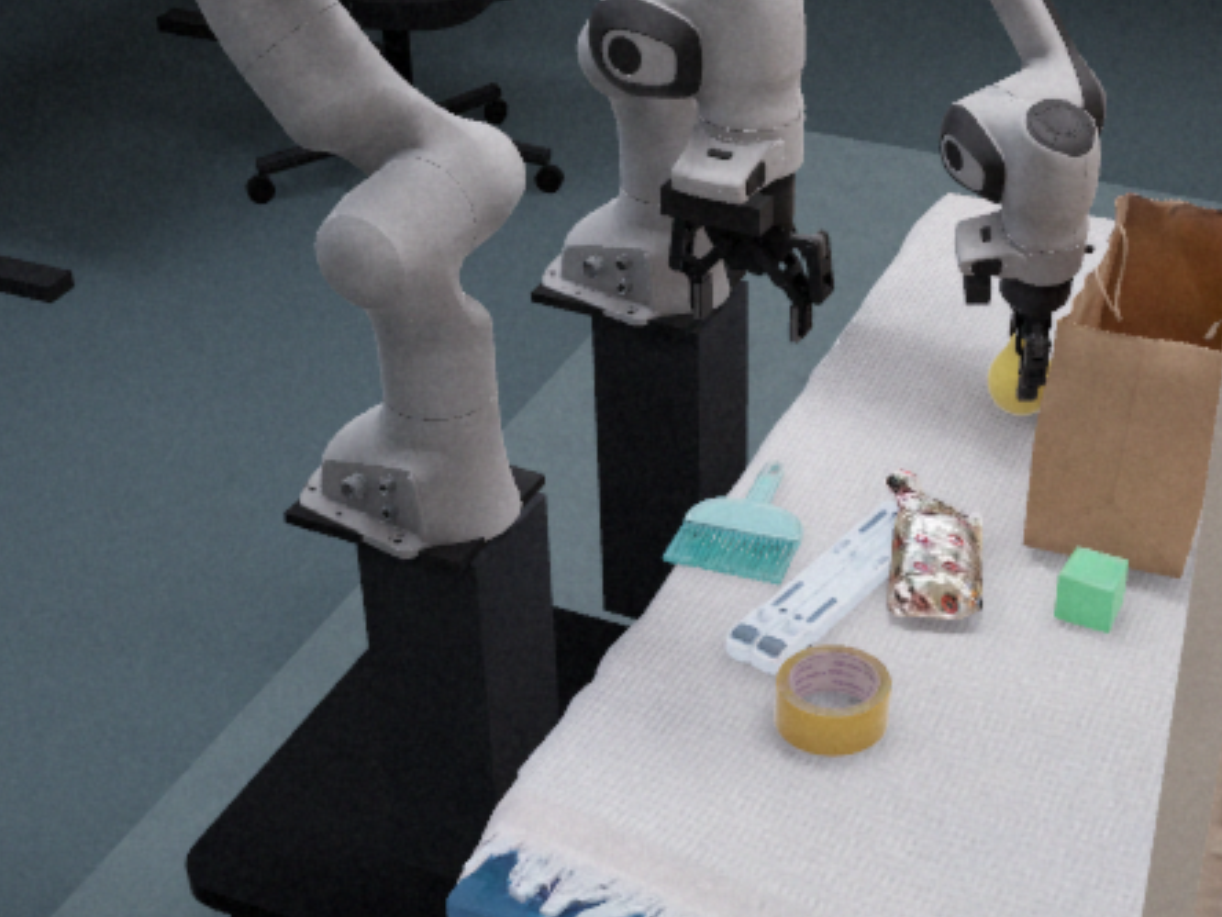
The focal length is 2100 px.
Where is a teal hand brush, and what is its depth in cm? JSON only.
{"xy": [780, 527], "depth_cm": 208.9}
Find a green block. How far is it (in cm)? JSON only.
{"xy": [1102, 579], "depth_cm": 195.2}
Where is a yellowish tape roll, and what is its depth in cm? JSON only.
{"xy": [813, 728], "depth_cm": 180.5}
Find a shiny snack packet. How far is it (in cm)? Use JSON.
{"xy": [923, 549], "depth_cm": 201.1}
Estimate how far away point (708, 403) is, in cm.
251.2
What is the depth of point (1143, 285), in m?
2.20
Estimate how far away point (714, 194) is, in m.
1.68
